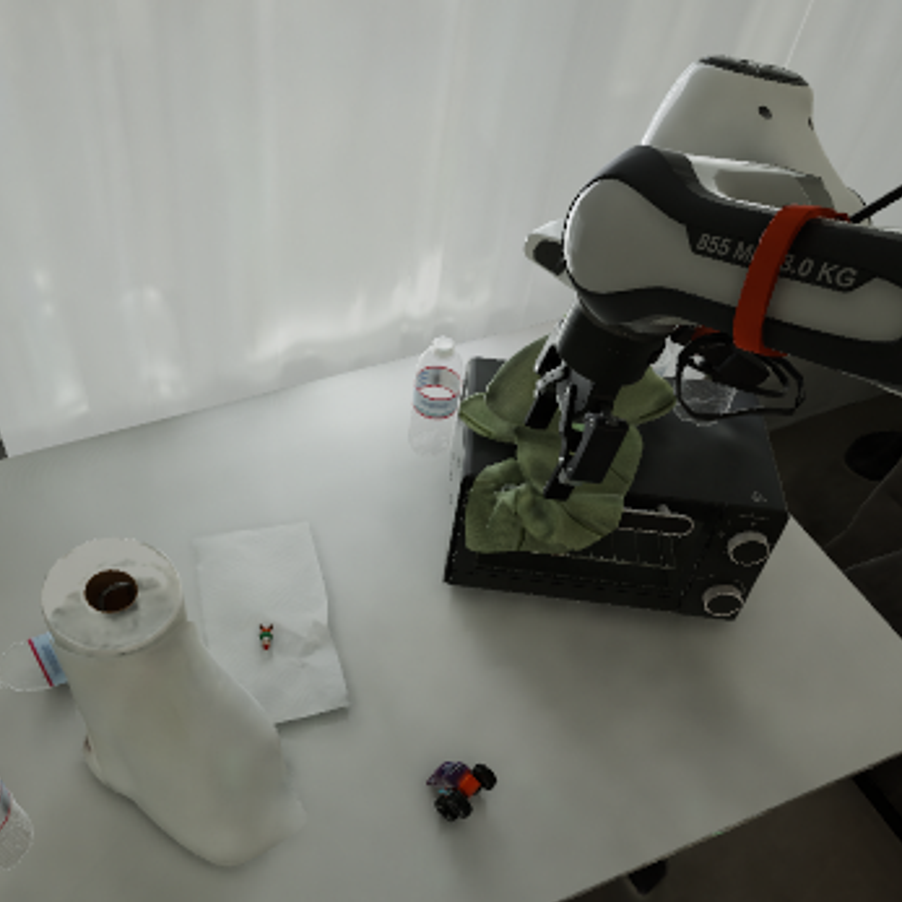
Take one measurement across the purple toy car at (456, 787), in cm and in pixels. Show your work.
True span ≈ 6.7 cm
Opposite edges: (436, 808), (480, 764)
Apparent span = √((480 - 436)² + (808 - 764)²) = 62 px
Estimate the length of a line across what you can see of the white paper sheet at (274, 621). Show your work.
True span ≈ 14.8 cm
Opposite edges: (208, 635), (327, 610)
Apparent span = √((327 - 208)² + (635 - 610)²) = 122 px
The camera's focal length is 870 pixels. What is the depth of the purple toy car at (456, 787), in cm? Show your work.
Distance = focal length × true span / apparent span = 870 × 6.7 / 62 = 94.0 cm
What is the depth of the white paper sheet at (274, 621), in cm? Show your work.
Distance = focal length × true span / apparent span = 870 × 14.8 / 122 = 105.5 cm
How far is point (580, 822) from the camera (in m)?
0.919
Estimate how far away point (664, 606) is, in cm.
105.9
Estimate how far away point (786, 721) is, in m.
0.996
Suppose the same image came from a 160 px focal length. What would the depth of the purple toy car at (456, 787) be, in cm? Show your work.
Distance = focal length × true span / apparent span = 160 × 6.7 / 62 = 17.3 cm
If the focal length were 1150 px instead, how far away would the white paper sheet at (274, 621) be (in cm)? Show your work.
Distance = focal length × true span / apparent span = 1150 × 14.8 / 122 = 139.5 cm
